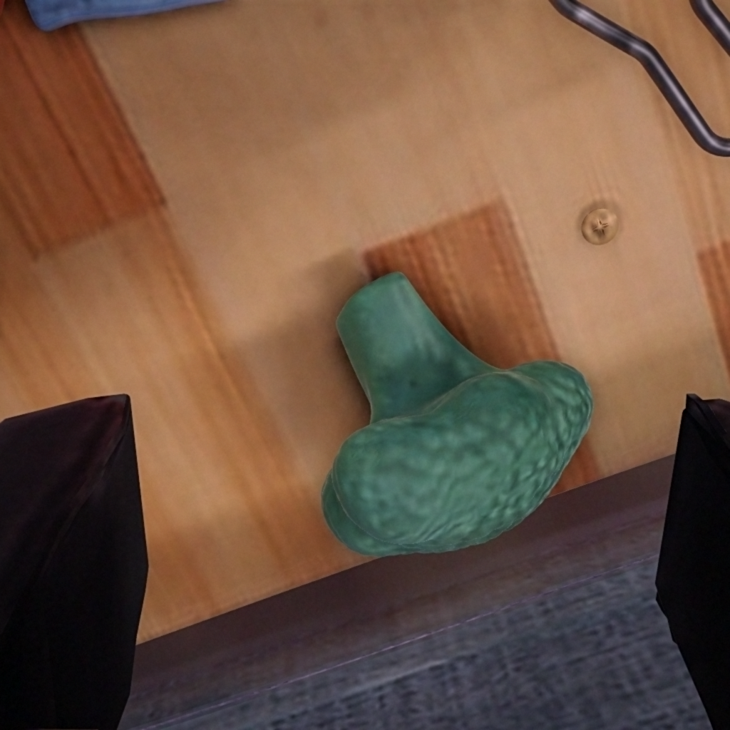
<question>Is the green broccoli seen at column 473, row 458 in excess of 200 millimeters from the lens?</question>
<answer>Nope.</answer>
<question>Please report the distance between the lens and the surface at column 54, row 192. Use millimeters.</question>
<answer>167 millimeters or so.</answer>
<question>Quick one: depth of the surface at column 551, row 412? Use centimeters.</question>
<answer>Roughly 14.5 centimeters.</answer>
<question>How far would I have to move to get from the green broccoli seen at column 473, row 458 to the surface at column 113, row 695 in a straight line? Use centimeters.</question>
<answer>approx 7.6 centimeters</answer>
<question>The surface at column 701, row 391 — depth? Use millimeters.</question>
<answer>Somewhere near 184 millimeters.</answer>
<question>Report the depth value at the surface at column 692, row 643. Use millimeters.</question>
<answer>Around 83 millimeters.</answer>
